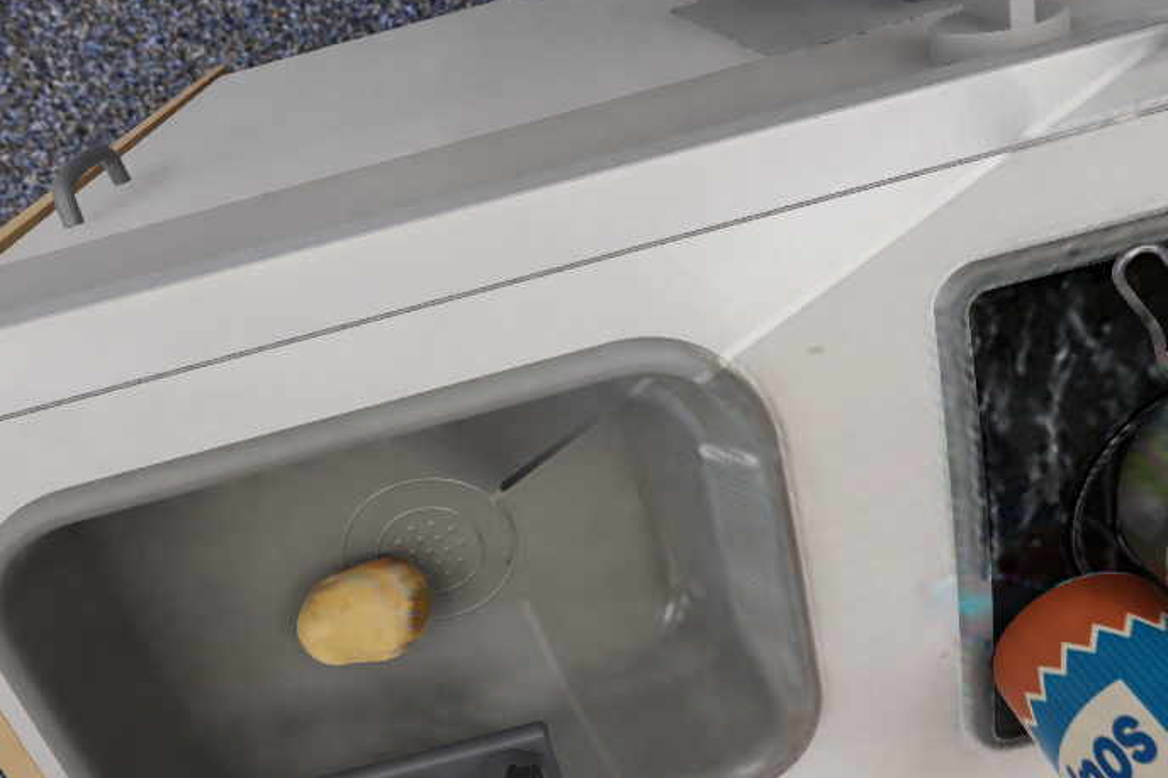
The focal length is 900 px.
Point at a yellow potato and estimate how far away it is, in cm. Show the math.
Pixel: (336, 622)
Endpoints: (298, 637), (430, 593)
Size in the image = √((430 - 298)² + (637 - 593)²) = 139 px
Actual size ≈ 4.9 cm
Depth = focal length × actual size / size in the image = 900 × 4.9 / 139 = 31.7 cm
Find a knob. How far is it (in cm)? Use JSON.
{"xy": [990, 12], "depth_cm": 25.3}
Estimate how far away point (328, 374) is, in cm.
25.0
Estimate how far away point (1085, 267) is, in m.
0.25
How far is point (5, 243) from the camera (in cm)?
35.5
